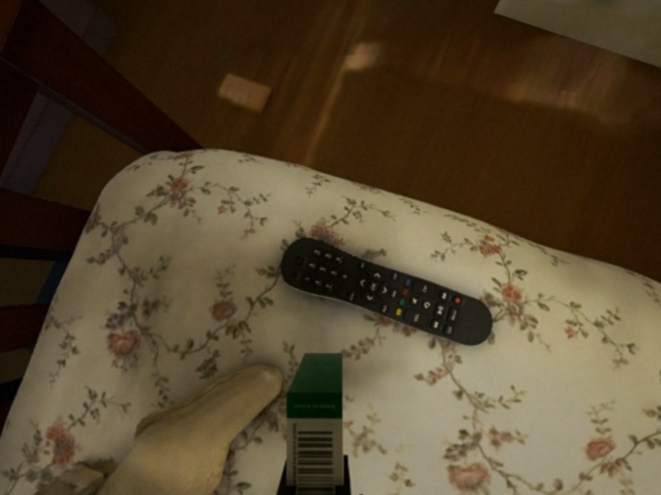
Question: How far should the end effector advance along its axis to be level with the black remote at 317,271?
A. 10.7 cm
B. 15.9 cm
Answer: A

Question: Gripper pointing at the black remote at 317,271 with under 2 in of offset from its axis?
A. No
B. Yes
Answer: A

